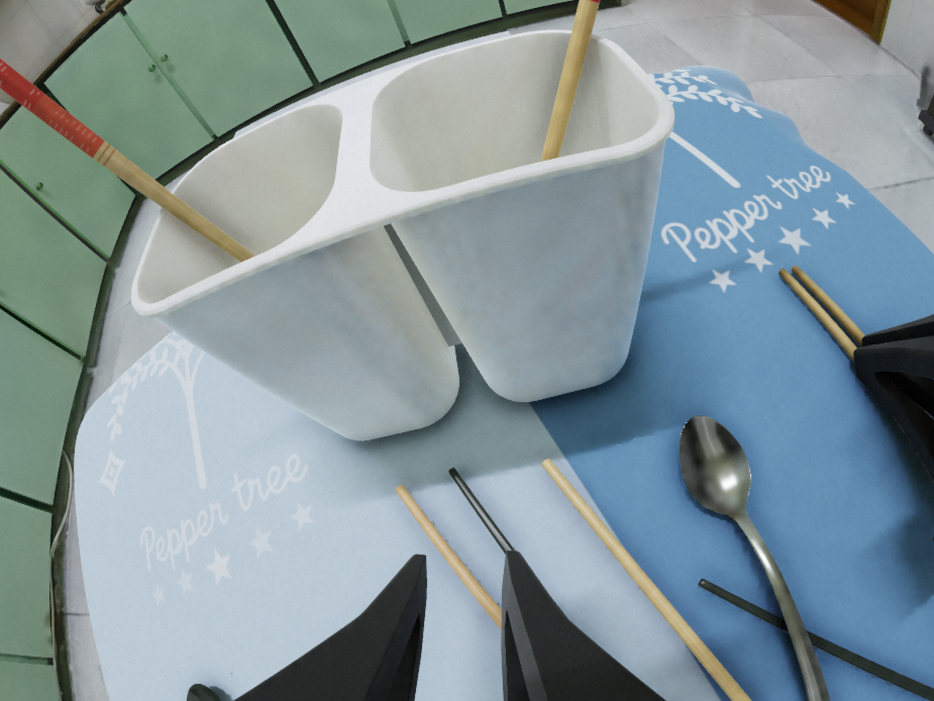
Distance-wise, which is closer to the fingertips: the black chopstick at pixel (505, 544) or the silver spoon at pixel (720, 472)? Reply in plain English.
Should be the black chopstick.

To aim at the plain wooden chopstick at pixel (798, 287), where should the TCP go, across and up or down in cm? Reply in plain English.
Move 15.3 cm right and 5.8 cm up.

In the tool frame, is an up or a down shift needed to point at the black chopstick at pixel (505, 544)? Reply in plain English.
In the gripper frame, pointing straight at the black chopstick at pixel (505, 544) requires the gripper to move down.

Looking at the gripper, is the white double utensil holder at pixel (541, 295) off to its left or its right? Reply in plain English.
Right!

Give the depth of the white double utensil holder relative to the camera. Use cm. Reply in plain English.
12.4 cm from the camera.

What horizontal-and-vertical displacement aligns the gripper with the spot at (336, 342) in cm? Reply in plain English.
Go 3.8 cm left and 4.7 cm up.

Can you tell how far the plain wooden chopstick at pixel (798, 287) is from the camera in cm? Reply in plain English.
That's 18.1 cm.

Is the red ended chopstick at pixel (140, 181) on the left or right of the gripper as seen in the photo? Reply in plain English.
Left, no doubt.

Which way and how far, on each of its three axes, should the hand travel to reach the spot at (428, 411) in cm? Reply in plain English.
It's 1.8 cm left, 0.4 cm up and 8.5 cm forward.

